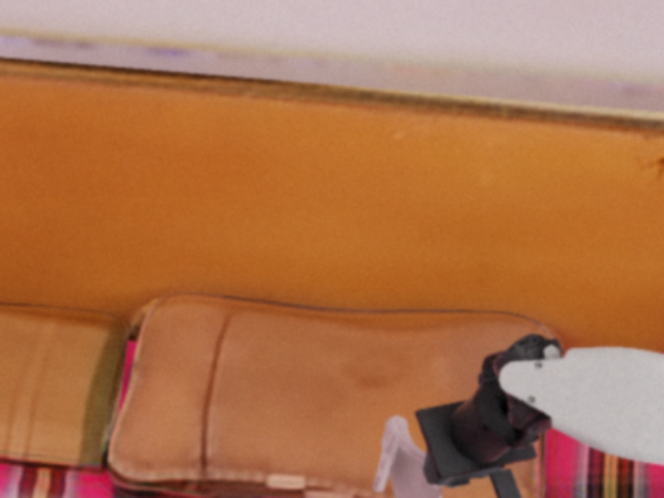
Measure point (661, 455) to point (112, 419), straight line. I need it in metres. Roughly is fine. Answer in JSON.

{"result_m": 0.8}

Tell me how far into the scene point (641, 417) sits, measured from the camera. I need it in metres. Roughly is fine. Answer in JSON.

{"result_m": 2.4}

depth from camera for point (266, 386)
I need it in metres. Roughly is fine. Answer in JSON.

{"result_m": 2.9}

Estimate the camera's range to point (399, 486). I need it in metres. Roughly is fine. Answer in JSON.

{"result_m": 2.7}

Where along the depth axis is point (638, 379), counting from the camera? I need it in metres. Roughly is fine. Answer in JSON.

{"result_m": 2.4}

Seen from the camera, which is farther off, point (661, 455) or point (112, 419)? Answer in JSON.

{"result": "point (112, 419)"}

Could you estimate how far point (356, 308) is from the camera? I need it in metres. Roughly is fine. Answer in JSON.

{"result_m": 3.0}

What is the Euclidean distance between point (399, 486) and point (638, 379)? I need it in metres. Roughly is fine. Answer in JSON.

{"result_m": 0.4}

